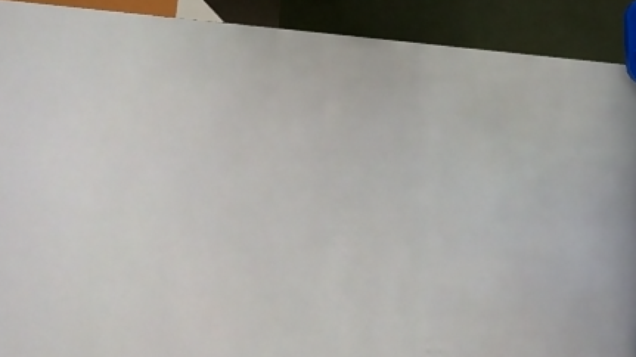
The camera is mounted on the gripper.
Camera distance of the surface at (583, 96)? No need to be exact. 36 cm.
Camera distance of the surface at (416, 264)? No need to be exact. 37 cm.
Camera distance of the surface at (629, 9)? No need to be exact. 35 cm.
